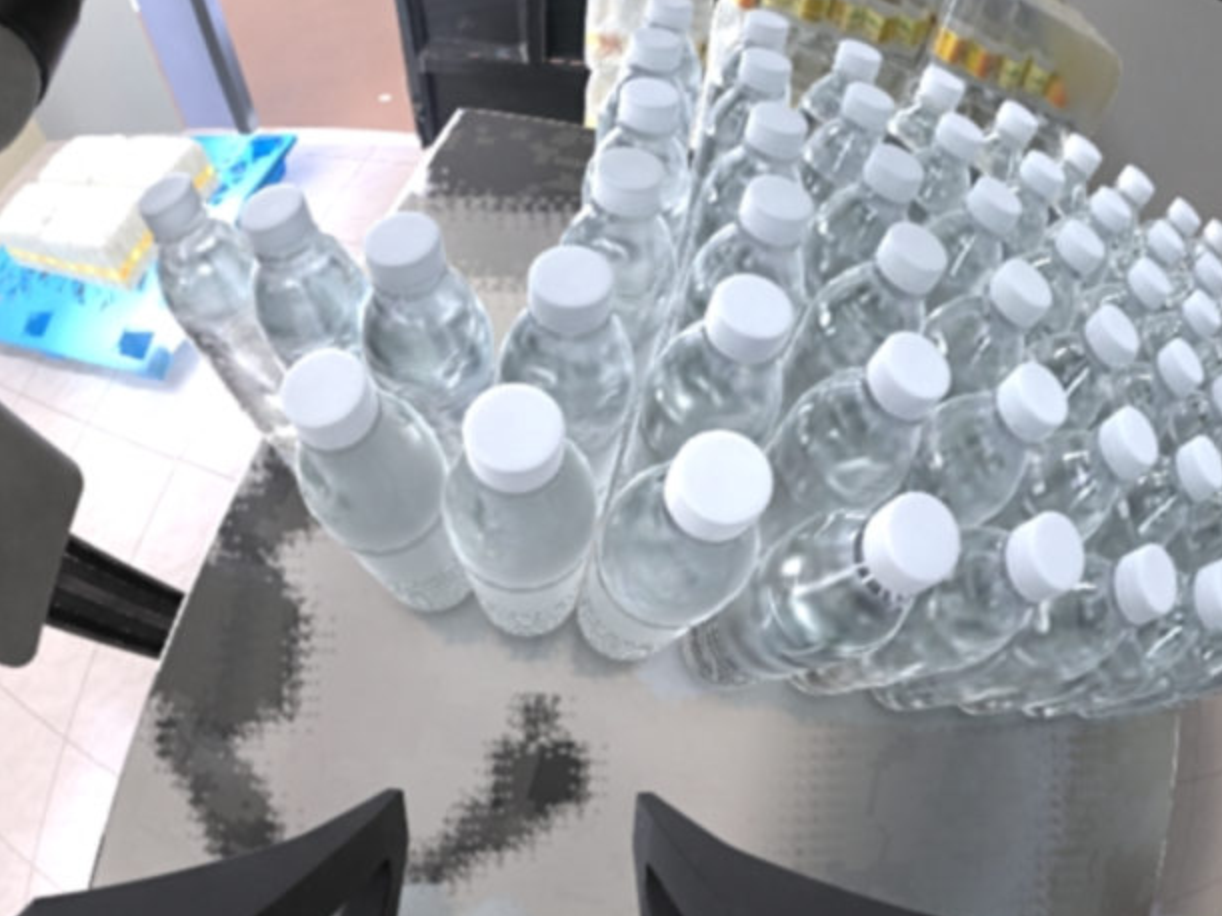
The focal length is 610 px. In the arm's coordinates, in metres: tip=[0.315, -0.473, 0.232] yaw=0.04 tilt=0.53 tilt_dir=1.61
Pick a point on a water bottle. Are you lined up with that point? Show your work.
Water bottle: pixel (655, 589)
Going straight down, the gripper lands at: (533, 753)
Gap right in the picture ≈ 0.039 m
Gap up in the picture ≈ 0.060 m
Picture right, in the arm's axes = (cos(yaw), sin(yaw)) = (cos(0.04), sin(0.04)) = (0.999, 0.040)
Picture up, in the arm's axes = (-sin(yaw), cos(yaw)) = (-0.040, 0.999)
Move = gap right × picture right + gap up × picture up = 0.039 × (0.999, 0.040) + 0.060 × (-0.040, 0.999) = (0.037, 0.061) m
Target = tip + move = (0.315, -0.473) + (0.037, 0.061) = (0.352, -0.412) m
Distance to move = √(0.037² + 0.061²) = 0.071 m
Lined up (within 0.02 m)? 0.071 ≥ 0.02, so no
